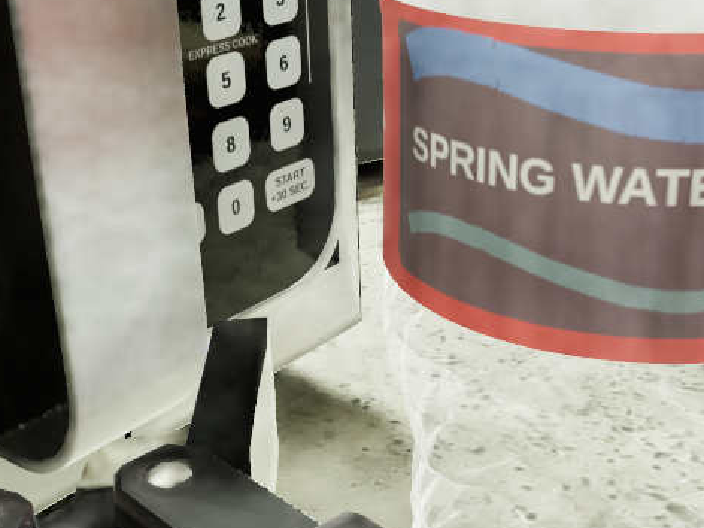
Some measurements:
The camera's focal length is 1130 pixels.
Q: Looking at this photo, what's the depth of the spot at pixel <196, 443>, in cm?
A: 12.1cm.
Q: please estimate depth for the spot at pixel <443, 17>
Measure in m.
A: 0.118m.
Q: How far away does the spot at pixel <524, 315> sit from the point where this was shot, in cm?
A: 12.4cm.
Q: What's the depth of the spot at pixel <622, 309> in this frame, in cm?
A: 11.9cm.
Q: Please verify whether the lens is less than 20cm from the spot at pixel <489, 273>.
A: Yes.
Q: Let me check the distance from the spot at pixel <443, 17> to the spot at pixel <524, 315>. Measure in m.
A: 0.033m.
